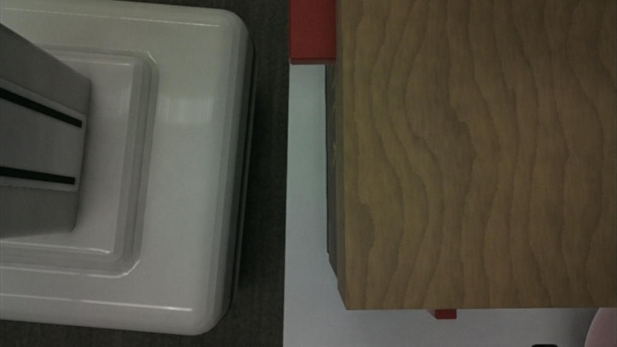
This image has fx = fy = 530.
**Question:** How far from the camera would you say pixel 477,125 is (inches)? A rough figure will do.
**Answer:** 6 inches

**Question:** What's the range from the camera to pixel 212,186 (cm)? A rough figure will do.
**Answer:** 77 centimeters

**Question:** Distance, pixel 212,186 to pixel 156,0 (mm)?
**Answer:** 543 millimeters

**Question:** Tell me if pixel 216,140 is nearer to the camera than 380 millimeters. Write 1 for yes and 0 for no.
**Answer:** 0

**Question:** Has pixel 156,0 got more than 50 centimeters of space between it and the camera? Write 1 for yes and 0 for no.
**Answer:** 1

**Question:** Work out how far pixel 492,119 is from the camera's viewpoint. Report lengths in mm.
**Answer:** 148 millimeters

